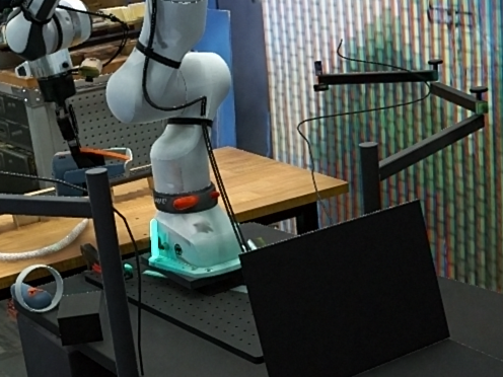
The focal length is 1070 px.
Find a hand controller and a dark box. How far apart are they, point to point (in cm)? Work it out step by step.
Hand controller: pixel (26, 299), depth ≈ 204.1 cm
Dark box: pixel (88, 327), depth ≈ 187.4 cm
Offset in the image plane ≈ 15.5 cm
Depth offset = 204.1 − 187.4 = 16.7 cm
Straight-line distance = √(offset in the image plane² + depth offset²) = √(15.5² + 16.7²) = 22.8 cm
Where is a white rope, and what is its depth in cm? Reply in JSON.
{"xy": [68, 240], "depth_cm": 240.9}
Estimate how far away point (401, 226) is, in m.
1.68
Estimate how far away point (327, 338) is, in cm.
160.0
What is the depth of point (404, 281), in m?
1.68
